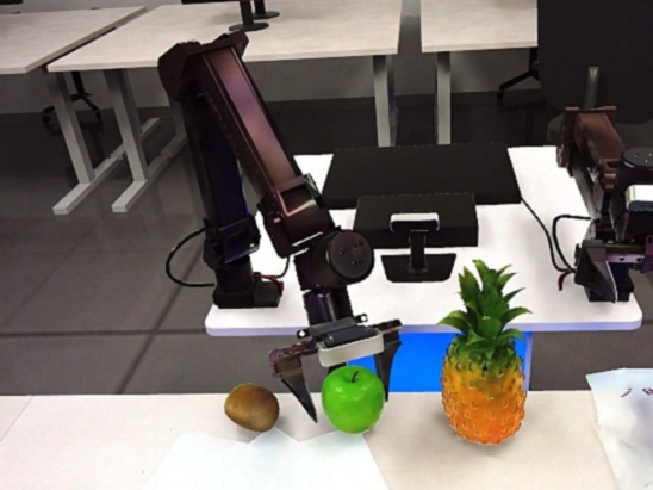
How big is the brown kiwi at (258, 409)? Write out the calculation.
Physical size ≈ 7.0 cm
Opposite edges: (227, 396), (278, 418)
Size in the image = sqrt((278 - 227)^2 + (418 - 396)^2) = 56 px
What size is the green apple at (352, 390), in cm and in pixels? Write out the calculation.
Physical size ≈ 8.4 cm
Opposite edges: (352, 364), (352, 433)
Size in the image = 433 - 364 = 69 px
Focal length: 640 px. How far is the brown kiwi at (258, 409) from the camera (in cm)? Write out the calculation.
Distance from the camera = focal length * physical size / size in the image = 640 * 7.0 / 56 = 80.0 cm
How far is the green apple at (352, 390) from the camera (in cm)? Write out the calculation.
Distance from the camera = focal length * physical size / size in the image = 640 * 8.4 / 69 = 77.9 cm
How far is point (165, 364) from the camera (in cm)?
213.1
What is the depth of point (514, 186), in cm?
134.3
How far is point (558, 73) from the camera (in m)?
2.262
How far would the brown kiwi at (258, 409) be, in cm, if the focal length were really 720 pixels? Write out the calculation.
Distance from the camera = focal length * physical size / size in the image = 720 * 7.0 / 56 = 90.0 cm
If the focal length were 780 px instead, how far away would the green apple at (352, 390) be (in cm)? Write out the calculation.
Distance from the camera = focal length * physical size / size in the image = 780 * 8.4 / 69 = 95.0 cm
